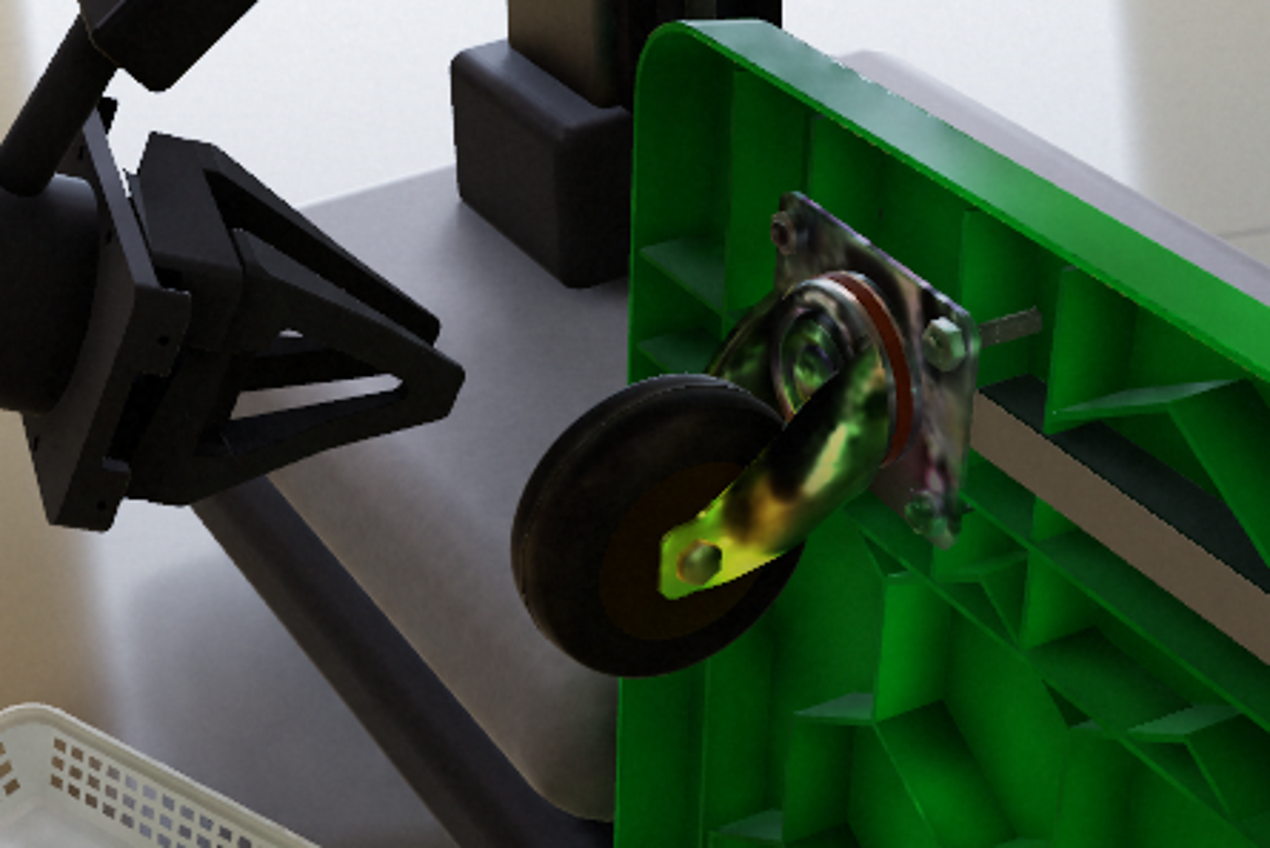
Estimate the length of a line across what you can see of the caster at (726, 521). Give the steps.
Real size ≈ 14.8 cm
Edges: (590, 668), (941, 291)
Size in the image = √((941 − 590)² + (668 − 291)²) = 515 px
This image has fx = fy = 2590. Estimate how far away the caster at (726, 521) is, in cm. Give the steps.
Depth = focal length × real size ÷ size in the image = 2590 × 14.8 ÷ 515 = 74.4 cm
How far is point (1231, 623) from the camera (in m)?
0.64
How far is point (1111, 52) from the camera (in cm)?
192.7
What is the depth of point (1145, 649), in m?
0.72
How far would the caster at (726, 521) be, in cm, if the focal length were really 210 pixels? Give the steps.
Depth = focal length × real size ÷ size in the image = 210 × 14.8 ÷ 515 = 6.0 cm
